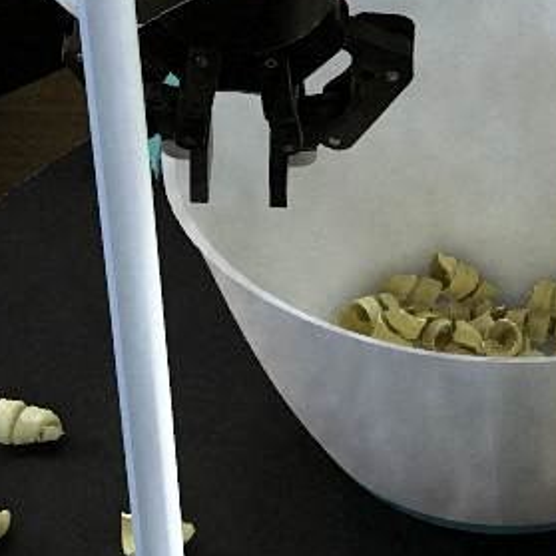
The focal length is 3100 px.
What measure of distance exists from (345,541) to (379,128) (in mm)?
204

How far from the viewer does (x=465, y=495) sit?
130.7 centimetres

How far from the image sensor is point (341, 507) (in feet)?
4.564

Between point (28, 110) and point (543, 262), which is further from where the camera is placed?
point (28, 110)

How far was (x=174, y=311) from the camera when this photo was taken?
4.960ft

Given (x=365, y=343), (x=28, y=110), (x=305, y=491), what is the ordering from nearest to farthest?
(x=365, y=343) < (x=305, y=491) < (x=28, y=110)

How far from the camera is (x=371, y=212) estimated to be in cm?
146.0

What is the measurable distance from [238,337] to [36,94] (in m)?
1.571

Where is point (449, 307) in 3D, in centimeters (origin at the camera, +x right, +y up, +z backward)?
(8.1, -1.4, -145.7)

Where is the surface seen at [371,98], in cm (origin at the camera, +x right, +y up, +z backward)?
(3.6, 6.9, -119.0)

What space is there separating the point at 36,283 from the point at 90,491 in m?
0.161

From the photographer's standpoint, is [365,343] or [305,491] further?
[305,491]

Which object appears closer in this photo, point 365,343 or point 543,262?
point 365,343

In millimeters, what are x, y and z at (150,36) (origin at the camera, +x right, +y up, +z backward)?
(-48, 91, -1173)

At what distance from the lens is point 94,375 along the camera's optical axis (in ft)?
4.847

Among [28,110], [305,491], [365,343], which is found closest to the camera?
[365,343]

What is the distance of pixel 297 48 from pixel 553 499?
0.819 feet

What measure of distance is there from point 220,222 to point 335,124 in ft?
0.588

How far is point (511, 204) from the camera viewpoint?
57.89 inches

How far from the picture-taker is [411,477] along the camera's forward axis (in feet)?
4.289

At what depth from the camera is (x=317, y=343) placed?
1250mm

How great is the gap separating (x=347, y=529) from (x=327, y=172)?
0.174 metres

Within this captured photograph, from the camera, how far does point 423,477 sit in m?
1.302
